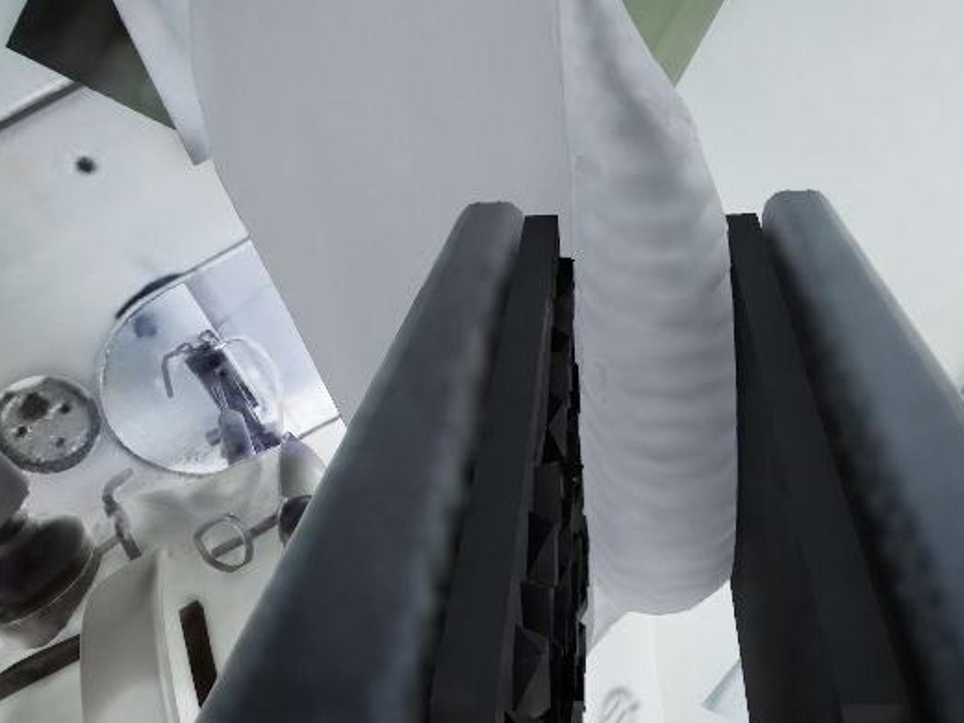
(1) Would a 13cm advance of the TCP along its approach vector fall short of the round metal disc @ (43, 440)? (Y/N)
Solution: Y.
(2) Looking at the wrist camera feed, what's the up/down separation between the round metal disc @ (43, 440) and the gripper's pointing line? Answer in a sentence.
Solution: Moving 13.8cm down aligns it.
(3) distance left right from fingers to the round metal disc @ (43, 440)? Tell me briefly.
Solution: Roughly 15.8cm to the left.
